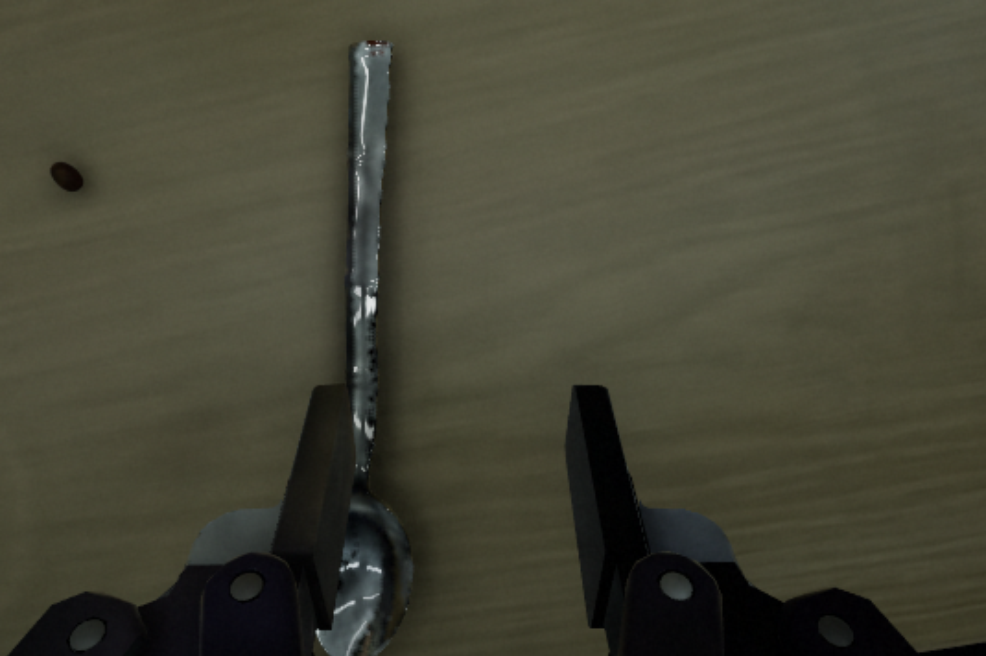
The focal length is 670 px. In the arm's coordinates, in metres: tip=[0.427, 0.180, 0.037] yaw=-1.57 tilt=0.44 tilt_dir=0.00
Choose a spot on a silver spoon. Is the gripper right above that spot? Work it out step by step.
Silver spoon: pixel (384, 537)
Spot straight below the gripper: (459, 348)
Offset right in the picture: about -0.022 m
Offset up in the picture: about -0.057 m
Picture right, in the arm's axes = (cos(yaw), sin(yaw)) = (cos(-1.57), sin(-1.57)) = (0.001, -1.000)
Picture up, in the arm's axes = (-sin(yaw), cos(yaw)) = (1.000, 0.001)
Move = offset right * picture right + offset up * picture up = -0.022 * (0.001, -1.000) + (-0.057) * (1.000, 0.001) = (-0.057, 0.022) m
Target = tip + move = (0.427, 0.180) + (-0.057, 0.022) = (0.370, 0.202) m
Length of the move = sqrt((-0.057)^2 + 0.022^2) = 0.061 m
Lined up (within 0.02 m)? 0.061 >= 0.02, so no
